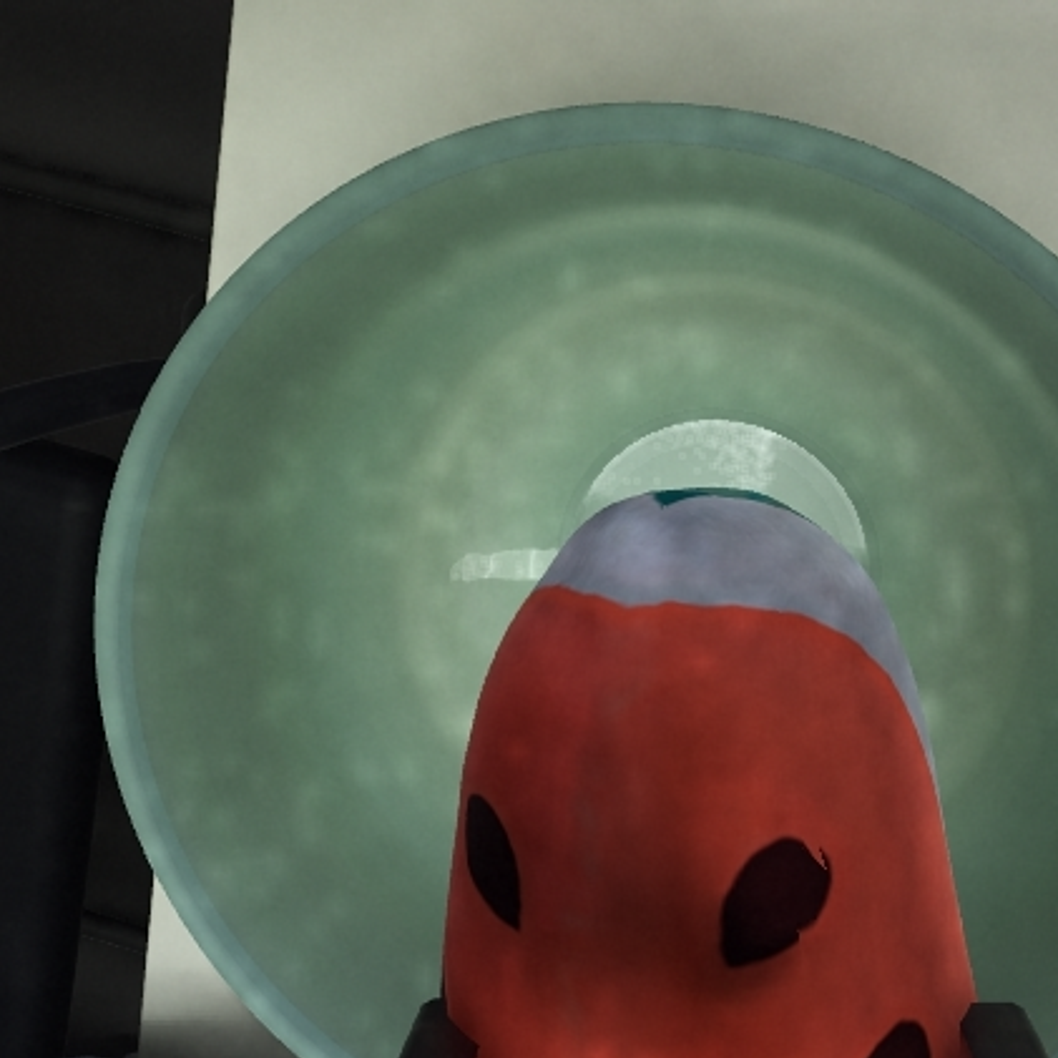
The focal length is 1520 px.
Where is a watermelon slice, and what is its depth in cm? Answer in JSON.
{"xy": [687, 983], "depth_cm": 11.4}
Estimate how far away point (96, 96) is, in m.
1.072
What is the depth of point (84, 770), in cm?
80.5
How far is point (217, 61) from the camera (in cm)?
105.2
